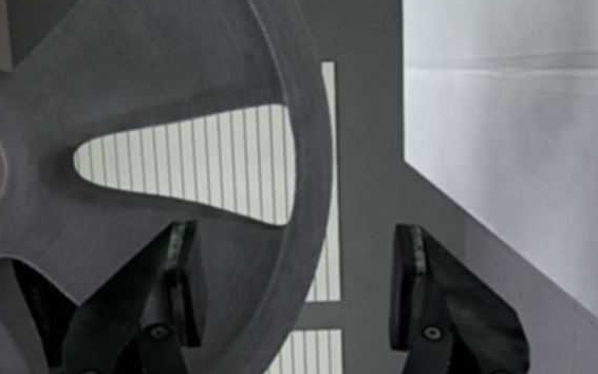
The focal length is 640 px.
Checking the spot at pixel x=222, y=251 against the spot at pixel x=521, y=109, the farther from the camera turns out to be the spot at pixel x=521, y=109.
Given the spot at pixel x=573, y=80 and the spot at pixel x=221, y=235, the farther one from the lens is the spot at pixel x=573, y=80.
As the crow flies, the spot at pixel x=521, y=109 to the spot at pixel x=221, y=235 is 31 centimetres.
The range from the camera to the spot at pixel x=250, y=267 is 28 centimetres.
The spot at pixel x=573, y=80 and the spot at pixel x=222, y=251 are 26 centimetres apart.
